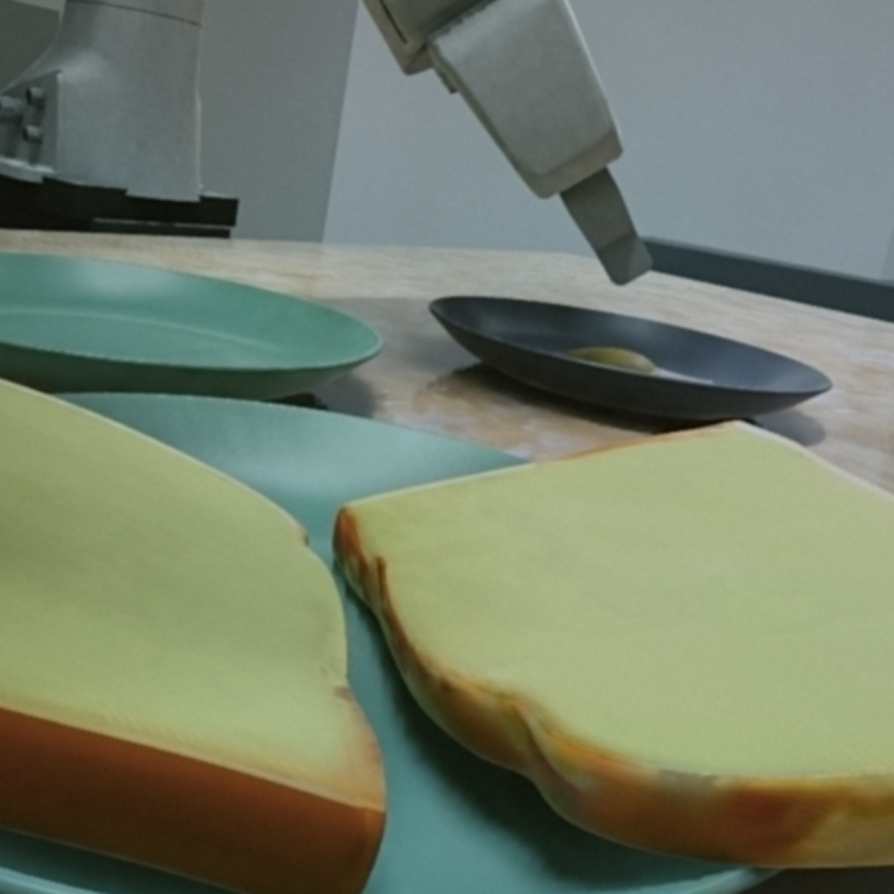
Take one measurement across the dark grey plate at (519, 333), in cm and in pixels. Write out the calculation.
Physical size ≈ 14.9 cm
Edge pixels: (440, 325), (810, 399)
Apparent size = √((810 - 440)² + (399 - 325)²) = 377 px
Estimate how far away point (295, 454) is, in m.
0.250
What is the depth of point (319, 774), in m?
0.102
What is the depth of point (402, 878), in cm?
12.4
